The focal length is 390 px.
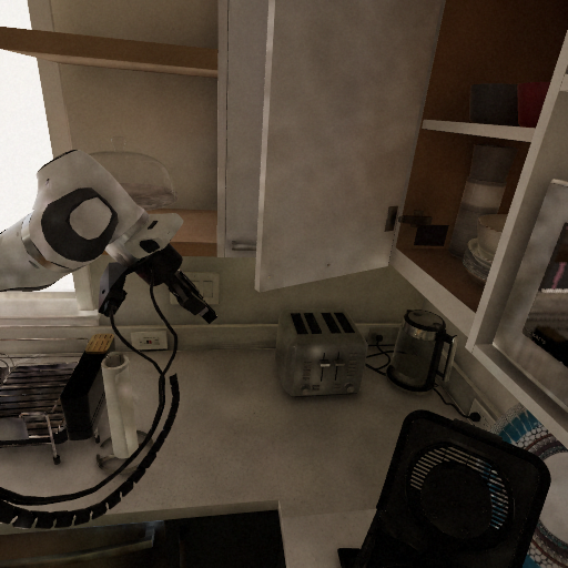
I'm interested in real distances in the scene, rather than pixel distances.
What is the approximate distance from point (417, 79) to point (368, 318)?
36.08 inches

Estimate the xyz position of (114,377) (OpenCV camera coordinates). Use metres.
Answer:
(-0.382, 0.212, 0.876)

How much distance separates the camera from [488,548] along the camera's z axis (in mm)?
468

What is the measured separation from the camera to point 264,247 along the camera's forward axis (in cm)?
77.5

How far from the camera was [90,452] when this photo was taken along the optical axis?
39.82 inches

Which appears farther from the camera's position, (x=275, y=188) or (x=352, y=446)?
(x=352, y=446)

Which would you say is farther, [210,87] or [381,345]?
[381,345]

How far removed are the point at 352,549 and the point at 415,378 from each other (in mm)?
617

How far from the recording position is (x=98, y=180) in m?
0.556

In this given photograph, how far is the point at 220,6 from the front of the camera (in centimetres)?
76.8

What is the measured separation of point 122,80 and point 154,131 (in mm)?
149

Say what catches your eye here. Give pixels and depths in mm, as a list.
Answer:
- open cabinet door (323, 191): 800 mm
- glass electric kettle (424, 350): 1251 mm
- toaster (302, 357): 1188 mm
- dish rack (66, 393): 952 mm

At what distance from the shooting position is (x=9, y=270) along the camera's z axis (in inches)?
20.84

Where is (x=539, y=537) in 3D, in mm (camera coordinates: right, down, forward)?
(525, 520, 796)

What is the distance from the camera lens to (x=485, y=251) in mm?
779

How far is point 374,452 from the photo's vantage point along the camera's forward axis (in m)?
1.081

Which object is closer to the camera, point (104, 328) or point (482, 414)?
point (482, 414)

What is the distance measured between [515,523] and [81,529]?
0.913 metres
